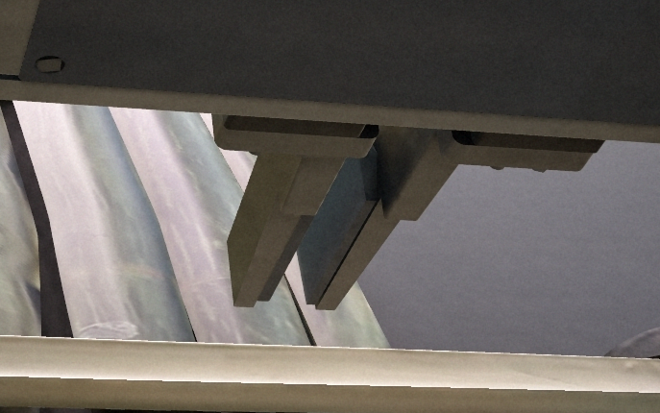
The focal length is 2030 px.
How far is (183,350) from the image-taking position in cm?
46.9

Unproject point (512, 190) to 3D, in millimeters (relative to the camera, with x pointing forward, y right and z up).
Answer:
(741, 67, 6)

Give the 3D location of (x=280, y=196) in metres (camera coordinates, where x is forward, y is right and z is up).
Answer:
(0.368, -0.009, 0.002)

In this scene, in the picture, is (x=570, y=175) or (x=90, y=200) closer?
(x=90, y=200)

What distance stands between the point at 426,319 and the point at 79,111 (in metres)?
0.14

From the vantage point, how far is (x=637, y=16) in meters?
0.31

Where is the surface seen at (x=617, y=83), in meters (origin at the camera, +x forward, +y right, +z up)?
(0.326, 0.046, 0.020)

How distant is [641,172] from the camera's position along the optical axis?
2.601 feet

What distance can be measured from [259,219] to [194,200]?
0.697ft

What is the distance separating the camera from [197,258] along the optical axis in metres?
0.55

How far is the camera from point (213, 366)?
0.47 m

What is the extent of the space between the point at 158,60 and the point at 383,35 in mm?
34

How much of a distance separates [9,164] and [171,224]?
6.6cm

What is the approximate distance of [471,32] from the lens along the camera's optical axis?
0.31 metres

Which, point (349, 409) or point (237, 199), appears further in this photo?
point (237, 199)

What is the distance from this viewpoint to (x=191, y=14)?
297 mm

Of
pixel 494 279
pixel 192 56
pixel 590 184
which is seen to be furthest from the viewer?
pixel 590 184

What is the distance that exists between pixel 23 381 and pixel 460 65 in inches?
6.32

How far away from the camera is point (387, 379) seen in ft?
1.57

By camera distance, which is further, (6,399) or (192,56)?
(6,399)

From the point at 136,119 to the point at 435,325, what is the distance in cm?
13.3

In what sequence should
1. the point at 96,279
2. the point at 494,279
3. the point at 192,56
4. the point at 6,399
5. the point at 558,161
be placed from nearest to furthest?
the point at 192,56, the point at 558,161, the point at 6,399, the point at 96,279, the point at 494,279

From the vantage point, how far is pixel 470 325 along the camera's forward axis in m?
0.60
